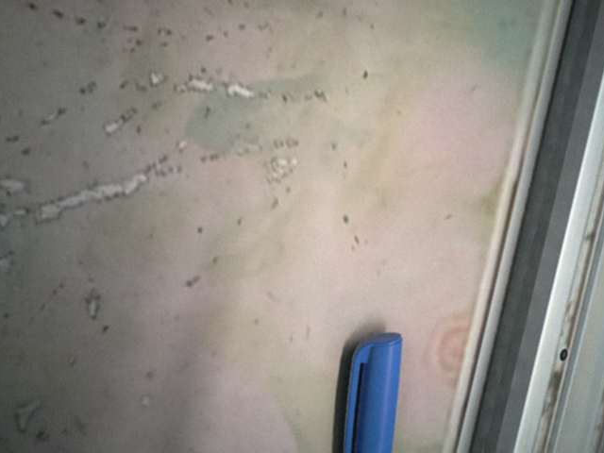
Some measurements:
Out of the spot at pixel <78, 334> and the spot at pixel <486, 452>, which one is the farther away? Reply in plain English. I think the spot at pixel <486, 452>.
Out of the spot at pixel <512, 96> and the spot at pixel <217, 116>, which one is the farther away? Reply in plain English. I think the spot at pixel <512, 96>.
Work out how far the blue pen cap at <382, 390> is from the camera's viewpoint. Roughly is fine. Reply in plain English. Estimated at 17 cm.
Depth of the spot at pixel <438, 114> from the viewer? Roughly is fine. Reply in plain English. That's 18 cm.
How far off is the spot at pixel <204, 177> from the spot at pixel <486, 452>? Roughly is fine. Reply in plain English. Just about 18 cm.
40 cm: is the spot at pixel <320, 222> farther than that from the camera? no
